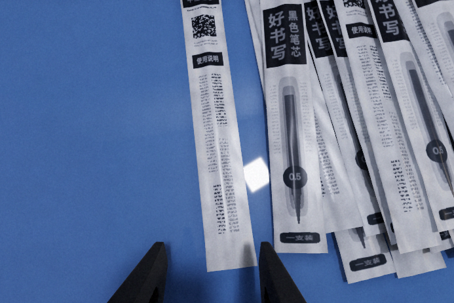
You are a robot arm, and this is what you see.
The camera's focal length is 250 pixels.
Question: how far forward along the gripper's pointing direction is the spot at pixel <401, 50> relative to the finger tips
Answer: 8.1 cm

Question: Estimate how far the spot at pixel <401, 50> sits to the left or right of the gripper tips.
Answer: Right 9.9 cm

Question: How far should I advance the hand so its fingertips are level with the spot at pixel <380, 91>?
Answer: 6.5 cm

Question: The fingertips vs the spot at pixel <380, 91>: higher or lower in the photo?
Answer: Lower

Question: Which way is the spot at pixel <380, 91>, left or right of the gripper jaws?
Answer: Right

